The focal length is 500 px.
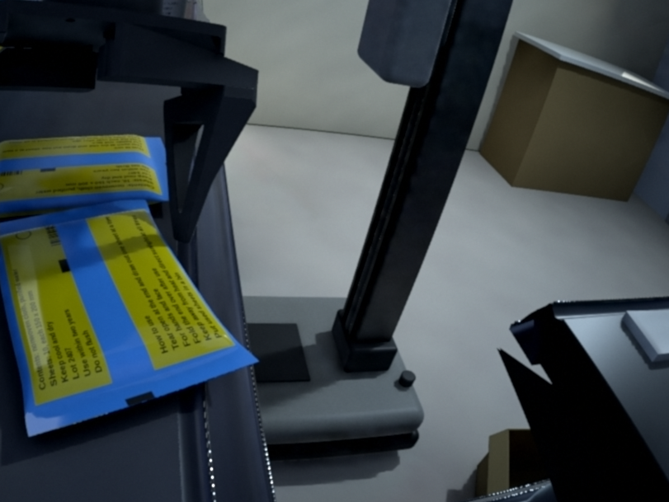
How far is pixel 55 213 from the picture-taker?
0.750 ft

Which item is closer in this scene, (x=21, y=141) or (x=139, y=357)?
(x=139, y=357)

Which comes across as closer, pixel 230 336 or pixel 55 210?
pixel 230 336

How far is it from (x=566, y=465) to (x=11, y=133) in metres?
0.394

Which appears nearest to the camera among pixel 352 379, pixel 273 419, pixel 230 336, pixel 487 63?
pixel 230 336

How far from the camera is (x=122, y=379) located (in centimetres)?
16.3

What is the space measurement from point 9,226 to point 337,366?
1108 mm

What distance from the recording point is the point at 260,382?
1162 millimetres

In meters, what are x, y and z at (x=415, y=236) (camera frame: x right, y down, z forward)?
(0.172, -0.031, 1.055)

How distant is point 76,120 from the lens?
1.102ft

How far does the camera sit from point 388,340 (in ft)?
4.103

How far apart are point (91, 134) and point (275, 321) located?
1.057 meters

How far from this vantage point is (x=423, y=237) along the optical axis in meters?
1.063

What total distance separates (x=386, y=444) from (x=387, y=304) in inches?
14.65

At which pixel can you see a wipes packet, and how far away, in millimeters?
(90, 274), 194 millimeters

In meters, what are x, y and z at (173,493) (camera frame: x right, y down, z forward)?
(-0.051, 0.079, 0.143)

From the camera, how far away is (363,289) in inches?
45.12

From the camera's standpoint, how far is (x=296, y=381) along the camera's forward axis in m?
1.189
